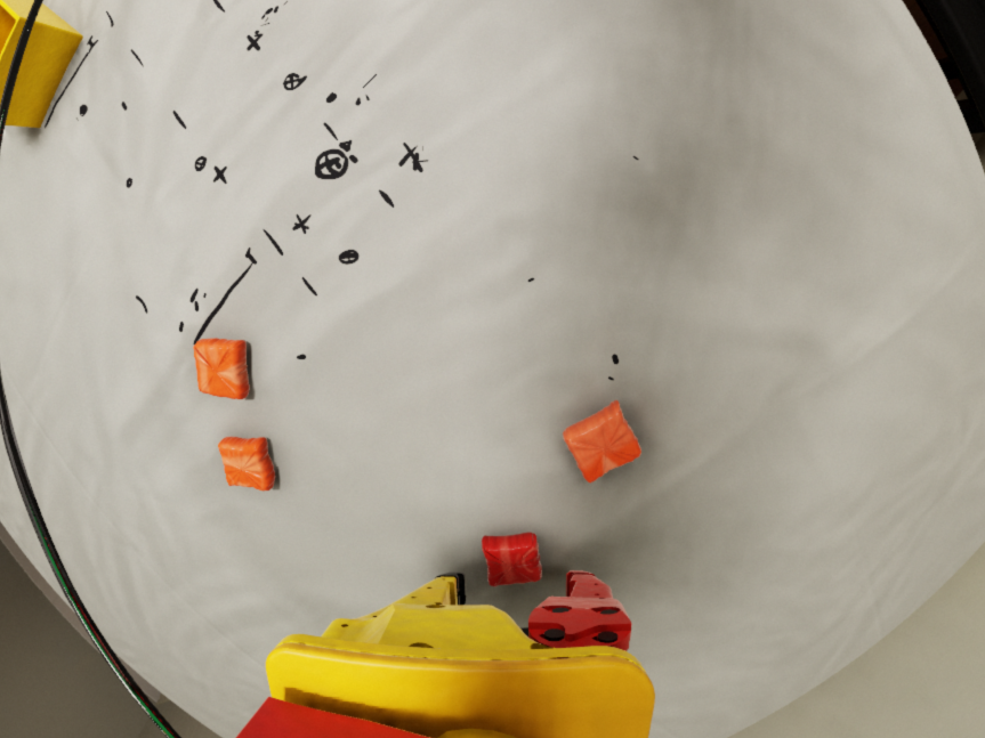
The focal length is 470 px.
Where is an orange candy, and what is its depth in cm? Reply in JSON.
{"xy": [605, 449], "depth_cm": 14.8}
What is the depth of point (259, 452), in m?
0.15
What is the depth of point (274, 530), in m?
0.17
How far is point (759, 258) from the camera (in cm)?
13.9
